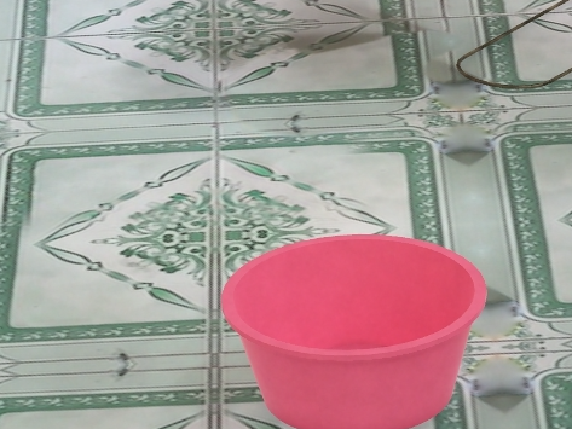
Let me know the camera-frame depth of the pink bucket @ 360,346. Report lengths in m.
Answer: Approximately 3.84 meters
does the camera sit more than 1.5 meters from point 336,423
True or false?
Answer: True
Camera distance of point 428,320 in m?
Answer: Approximately 3.80 meters
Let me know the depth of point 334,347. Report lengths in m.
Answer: Approximately 3.84 meters
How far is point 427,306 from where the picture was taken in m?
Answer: Approximately 3.80 meters
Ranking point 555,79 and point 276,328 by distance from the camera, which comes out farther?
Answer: Point 555,79
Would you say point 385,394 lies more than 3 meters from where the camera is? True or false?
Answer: True
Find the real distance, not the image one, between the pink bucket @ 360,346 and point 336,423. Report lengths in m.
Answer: Approximately 0.20 meters
